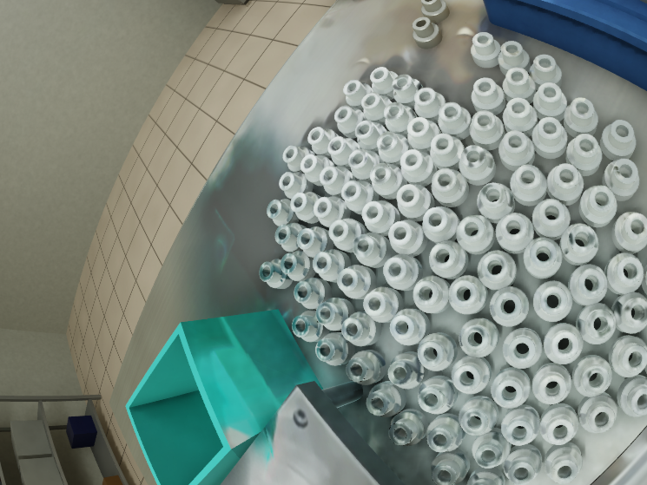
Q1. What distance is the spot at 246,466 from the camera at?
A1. about 9.5 inches

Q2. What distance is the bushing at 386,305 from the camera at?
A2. about 10.4 inches

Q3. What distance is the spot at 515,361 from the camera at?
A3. about 7.8 inches

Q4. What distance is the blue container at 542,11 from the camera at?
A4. about 8.2 inches

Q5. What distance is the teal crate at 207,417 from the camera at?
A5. about 13.9 inches

